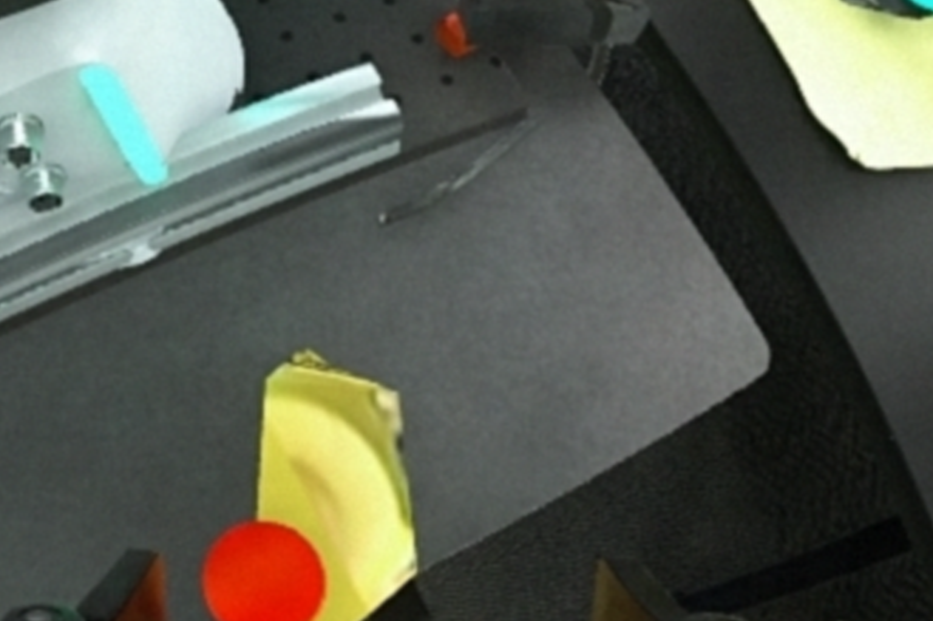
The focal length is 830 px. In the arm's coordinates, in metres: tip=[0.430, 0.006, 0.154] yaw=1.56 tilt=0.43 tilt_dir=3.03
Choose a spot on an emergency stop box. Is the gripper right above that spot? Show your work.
Emergency stop box: at (270, 579)
Spot straight below the gripper: (359, 590)
Offset right in the picture ≈ -0.024 m
Offset up in the picture ≈ 0.002 m
Picture right, in the arm's axes = (cos(yaw), sin(yaw)) = (cos(1.56), sin(1.56)) = (0.011, 1.000)
Picture up, in the arm's axes = (-sin(yaw), cos(yaw)) = (-1.000, 0.011)
Move = offset right × picture right + offset up × picture up = -0.024 × (0.011, 1.000) + 0.002 × (-1.000, 0.011) = (-0.002, -0.024) m
Target = tip + move = (0.430, 0.006) + (-0.002, -0.024) = (0.428, -0.018) m
Distance to move = √((-0.002)² + (-0.024)²) = 0.024 m
Lined up (within 0.02 m)? 0.024 ≥ 0.02, so no
